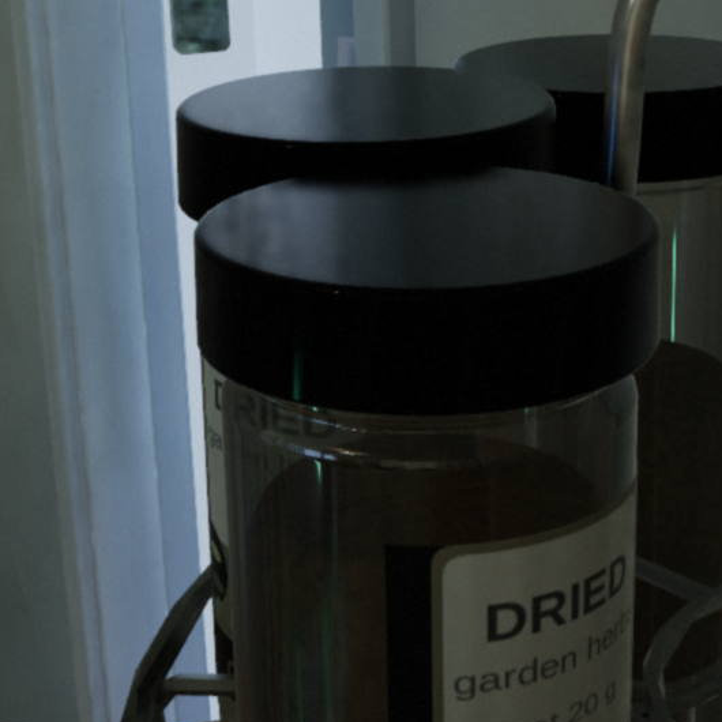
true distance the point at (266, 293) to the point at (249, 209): 2.1 cm
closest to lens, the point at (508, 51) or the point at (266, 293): the point at (266, 293)
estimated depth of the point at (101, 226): 138.7 cm
